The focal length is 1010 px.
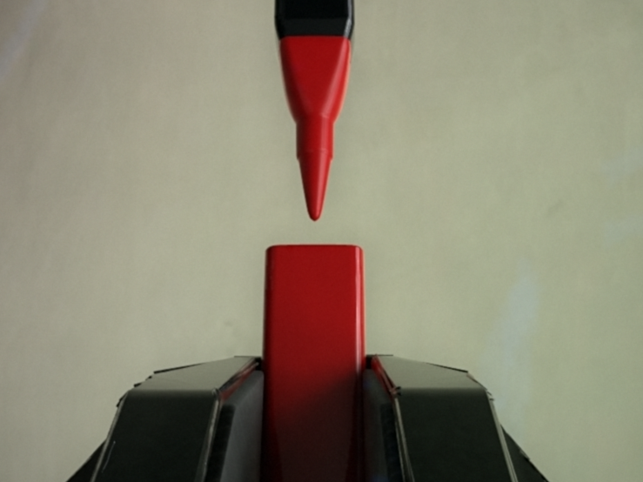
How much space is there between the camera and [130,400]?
0.243ft

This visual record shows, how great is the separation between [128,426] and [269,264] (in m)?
0.04

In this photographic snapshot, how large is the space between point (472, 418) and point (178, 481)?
21 millimetres

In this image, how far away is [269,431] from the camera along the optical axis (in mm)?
99

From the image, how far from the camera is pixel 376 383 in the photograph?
0.293 ft

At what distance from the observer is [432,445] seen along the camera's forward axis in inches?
2.69

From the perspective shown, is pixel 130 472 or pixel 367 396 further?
pixel 367 396

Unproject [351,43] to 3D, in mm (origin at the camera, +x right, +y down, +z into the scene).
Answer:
(4, -24, 121)

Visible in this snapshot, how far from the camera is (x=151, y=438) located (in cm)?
6.9

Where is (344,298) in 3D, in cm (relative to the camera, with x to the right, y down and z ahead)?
(0.2, 0.6, 10.4)

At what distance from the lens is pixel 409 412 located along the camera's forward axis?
0.07 m

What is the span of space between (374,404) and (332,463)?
0.02m

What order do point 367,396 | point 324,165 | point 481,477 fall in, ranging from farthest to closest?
point 324,165 → point 367,396 → point 481,477

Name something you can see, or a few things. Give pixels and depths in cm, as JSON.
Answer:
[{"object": "black marker", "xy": [319, 13], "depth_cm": 11.9}]

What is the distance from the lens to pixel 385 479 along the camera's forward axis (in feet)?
0.23

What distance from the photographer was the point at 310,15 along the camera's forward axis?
4.69 inches

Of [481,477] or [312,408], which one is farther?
[312,408]
